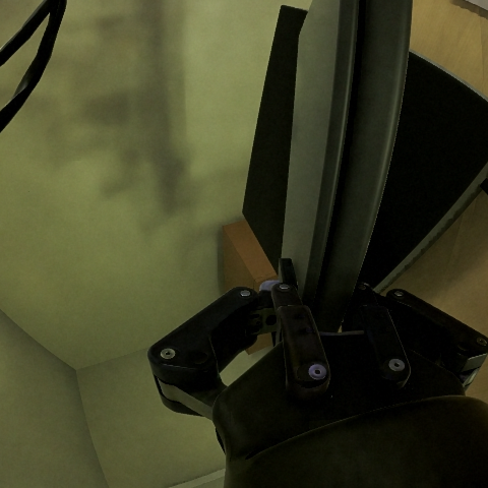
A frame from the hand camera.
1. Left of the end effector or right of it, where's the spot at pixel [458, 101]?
Right.
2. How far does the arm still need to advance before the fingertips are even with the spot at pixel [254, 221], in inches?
16.9 in.
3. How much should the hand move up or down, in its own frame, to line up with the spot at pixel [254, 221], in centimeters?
Down: 7.5 cm.
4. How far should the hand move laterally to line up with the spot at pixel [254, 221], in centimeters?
Left: 5.8 cm.
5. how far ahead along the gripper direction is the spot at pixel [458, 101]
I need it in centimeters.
2.8 cm.
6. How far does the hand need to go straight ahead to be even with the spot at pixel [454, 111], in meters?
0.031 m.
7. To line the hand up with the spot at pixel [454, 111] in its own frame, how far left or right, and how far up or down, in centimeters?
Right: 12.5 cm, up: 12.3 cm.
